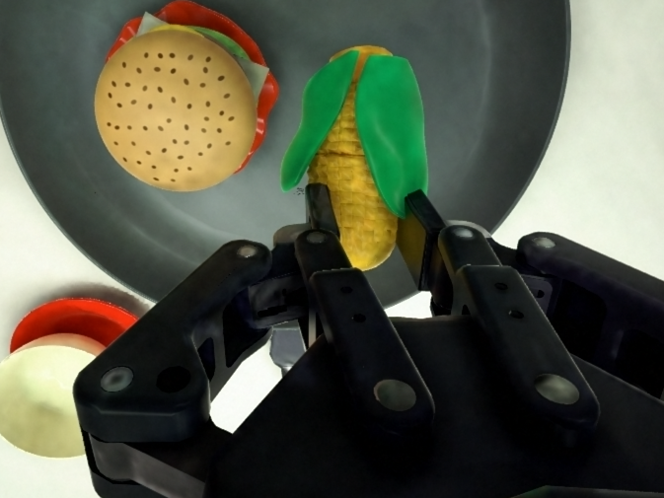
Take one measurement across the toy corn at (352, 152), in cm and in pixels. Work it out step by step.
Real span ≈ 4.7 cm
Opposite edges: (295, 135), (428, 176)
Apparent span = √((428 − 295)² + (176 − 135)²) = 139 px
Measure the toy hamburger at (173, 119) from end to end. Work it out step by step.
Real span ≈ 8.0 cm
Opposite edges: (143, 181), (225, 16)
Apparent span = √((225 − 143)² + (181 − 16)²) = 184 px
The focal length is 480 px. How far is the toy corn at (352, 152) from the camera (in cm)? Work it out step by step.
Distance = focal length × real span / apparent span = 480 × 4.7 / 139 = 16.2 cm
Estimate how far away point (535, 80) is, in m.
0.219
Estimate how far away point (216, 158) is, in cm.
18.8
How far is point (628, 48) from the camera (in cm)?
23.8
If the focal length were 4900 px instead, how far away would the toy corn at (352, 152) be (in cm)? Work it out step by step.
Distance = focal length × real span / apparent span = 4900 × 4.7 / 139 = 165.7 cm
